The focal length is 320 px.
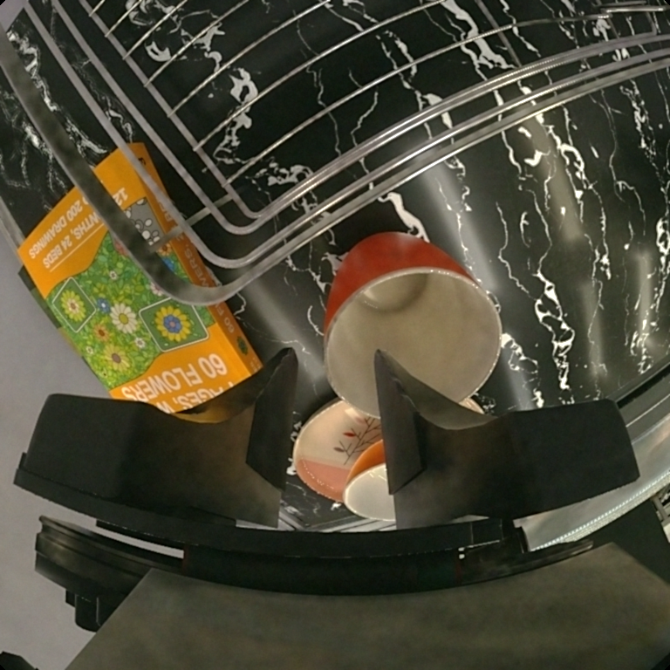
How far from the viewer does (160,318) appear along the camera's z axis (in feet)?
0.597

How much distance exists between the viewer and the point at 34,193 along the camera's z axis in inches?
7.07

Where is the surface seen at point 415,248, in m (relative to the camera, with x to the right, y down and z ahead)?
(0.037, -0.039, 0.140)

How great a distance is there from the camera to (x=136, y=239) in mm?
107

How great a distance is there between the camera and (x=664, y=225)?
0.184 metres

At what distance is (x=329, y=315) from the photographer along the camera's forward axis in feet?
0.459

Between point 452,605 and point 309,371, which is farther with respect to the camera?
point 309,371

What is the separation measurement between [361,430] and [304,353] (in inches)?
4.01

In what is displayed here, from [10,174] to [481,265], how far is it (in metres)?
0.428

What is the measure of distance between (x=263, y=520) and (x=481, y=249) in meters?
0.217

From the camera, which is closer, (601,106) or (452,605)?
(452,605)

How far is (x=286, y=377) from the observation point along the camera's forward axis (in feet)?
0.412

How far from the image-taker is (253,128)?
173 millimetres

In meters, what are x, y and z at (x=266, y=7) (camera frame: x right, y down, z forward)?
(-0.043, -0.207, 0.126)

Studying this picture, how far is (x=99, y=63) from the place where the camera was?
10.0 centimetres

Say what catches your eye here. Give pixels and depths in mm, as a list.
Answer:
- silver wire dish rack (151, 270): 109 mm

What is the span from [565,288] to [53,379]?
1.657ft

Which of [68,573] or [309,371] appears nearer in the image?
[68,573]
